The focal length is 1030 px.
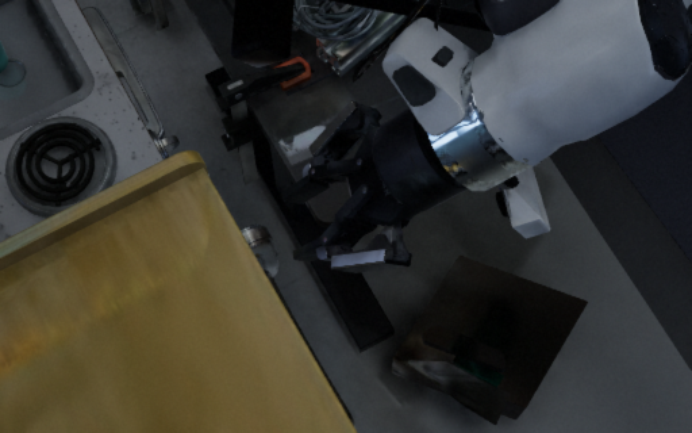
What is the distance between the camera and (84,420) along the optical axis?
72.1cm

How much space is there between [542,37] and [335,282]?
112.6 cm

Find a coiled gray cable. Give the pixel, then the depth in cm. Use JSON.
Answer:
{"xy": [353, 20], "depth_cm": 112.0}

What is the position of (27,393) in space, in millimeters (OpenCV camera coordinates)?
(-225, 124, 728)

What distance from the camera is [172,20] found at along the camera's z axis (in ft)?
6.559

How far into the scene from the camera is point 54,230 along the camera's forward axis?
2.470ft

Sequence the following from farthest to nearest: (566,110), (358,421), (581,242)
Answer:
(581,242), (358,421), (566,110)

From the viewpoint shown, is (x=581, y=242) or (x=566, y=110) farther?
(x=581, y=242)

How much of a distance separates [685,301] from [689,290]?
0.022 m

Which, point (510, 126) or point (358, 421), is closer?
point (510, 126)

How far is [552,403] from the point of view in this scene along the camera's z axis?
1.725 m

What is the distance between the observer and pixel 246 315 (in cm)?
74.8

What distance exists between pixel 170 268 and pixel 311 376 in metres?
0.132

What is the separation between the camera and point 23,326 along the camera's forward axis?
74.6 centimetres

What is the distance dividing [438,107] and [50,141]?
0.717 m

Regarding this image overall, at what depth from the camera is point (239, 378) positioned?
28.80 inches

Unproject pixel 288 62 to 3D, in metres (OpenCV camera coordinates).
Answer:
(-0.064, -0.170, 1.143)

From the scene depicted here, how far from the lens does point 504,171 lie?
72.0cm
